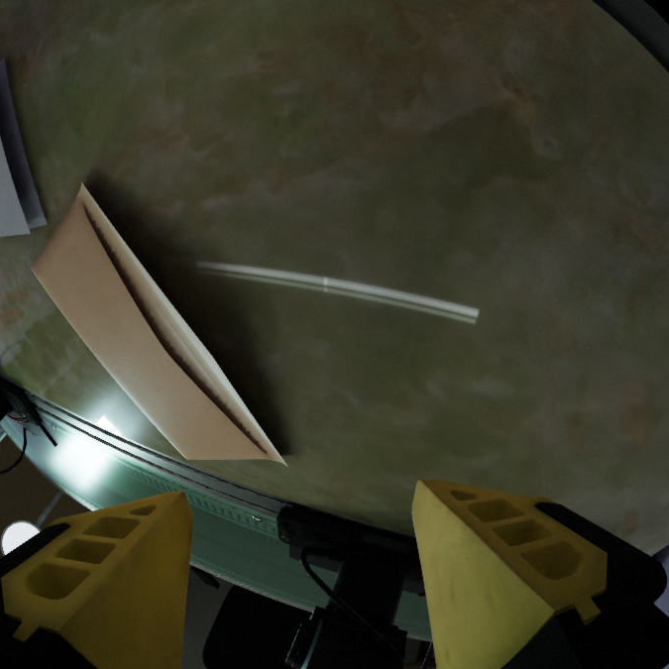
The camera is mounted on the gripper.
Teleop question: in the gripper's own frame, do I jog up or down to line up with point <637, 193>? up
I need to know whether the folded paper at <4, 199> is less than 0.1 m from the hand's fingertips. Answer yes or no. no
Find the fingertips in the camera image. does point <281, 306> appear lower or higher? higher
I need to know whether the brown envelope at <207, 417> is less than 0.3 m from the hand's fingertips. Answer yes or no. yes
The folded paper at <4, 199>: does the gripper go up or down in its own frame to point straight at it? up
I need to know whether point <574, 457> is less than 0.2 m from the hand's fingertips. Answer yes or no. yes
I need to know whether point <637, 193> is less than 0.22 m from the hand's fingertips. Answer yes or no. yes
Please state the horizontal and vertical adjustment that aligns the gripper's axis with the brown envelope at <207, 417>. 0.061 m left, then 0.060 m down
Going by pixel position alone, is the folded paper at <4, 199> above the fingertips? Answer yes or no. yes
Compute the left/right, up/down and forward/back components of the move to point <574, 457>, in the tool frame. 0.158 m right, then 0.036 m down, then 0.051 m forward
